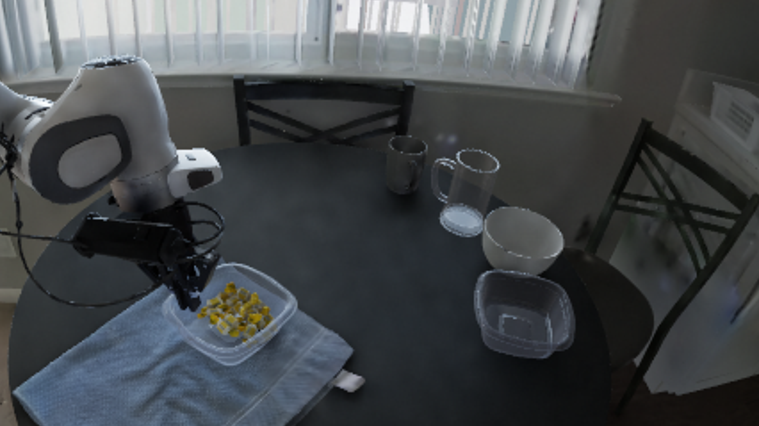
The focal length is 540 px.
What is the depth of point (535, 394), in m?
0.754
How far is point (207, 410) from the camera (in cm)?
70.2
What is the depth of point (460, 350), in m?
0.825
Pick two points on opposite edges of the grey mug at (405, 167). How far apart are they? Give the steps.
Physical span: about 13.5 cm
Endpoints: (402, 193), (409, 135)
Apparent span = sqrt((409 - 402)^2 + (193 - 135)^2) = 58 px
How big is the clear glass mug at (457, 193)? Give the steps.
Physical span: about 16.9 cm
Endpoints: (448, 229), (470, 149)
Apparent span = sqrt((470 - 448)^2 + (229 - 149)^2) = 83 px
